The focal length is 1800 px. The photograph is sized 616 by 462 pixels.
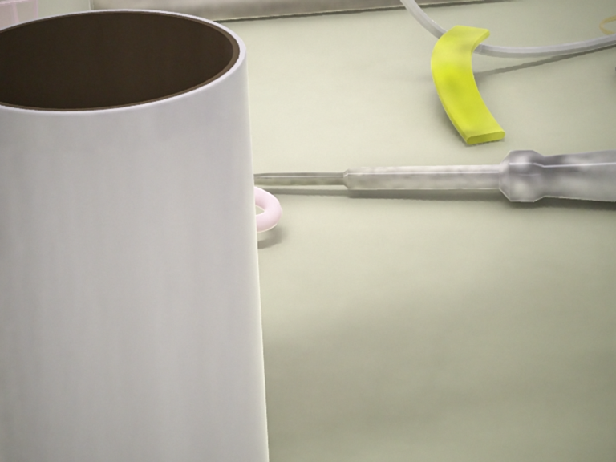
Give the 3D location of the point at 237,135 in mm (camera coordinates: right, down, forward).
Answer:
(-9, -13, 240)

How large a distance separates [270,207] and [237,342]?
16.9cm

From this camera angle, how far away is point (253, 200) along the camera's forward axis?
250 mm

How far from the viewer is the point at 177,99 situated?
0.229 meters

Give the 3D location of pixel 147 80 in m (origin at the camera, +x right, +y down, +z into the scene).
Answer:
(-0.024, -0.022, 0.264)

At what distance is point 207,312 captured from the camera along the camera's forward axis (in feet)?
0.799

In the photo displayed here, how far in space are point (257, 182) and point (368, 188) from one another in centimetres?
2.8

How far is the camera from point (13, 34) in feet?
0.839

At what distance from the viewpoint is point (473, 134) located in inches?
18.37

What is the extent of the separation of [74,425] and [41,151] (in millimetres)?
41

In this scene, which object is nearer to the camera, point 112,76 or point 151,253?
point 151,253

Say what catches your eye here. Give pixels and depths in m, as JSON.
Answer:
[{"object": "screwdriver", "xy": [593, 180], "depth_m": 0.426}]

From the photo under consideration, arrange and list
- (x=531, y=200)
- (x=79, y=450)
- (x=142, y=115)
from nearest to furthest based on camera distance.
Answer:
1. (x=142, y=115)
2. (x=79, y=450)
3. (x=531, y=200)

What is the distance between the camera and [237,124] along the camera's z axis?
24.0cm

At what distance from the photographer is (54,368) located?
0.794 ft

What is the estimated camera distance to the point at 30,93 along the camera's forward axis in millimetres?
261

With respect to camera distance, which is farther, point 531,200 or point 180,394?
point 531,200

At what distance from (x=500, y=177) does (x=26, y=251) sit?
214 mm
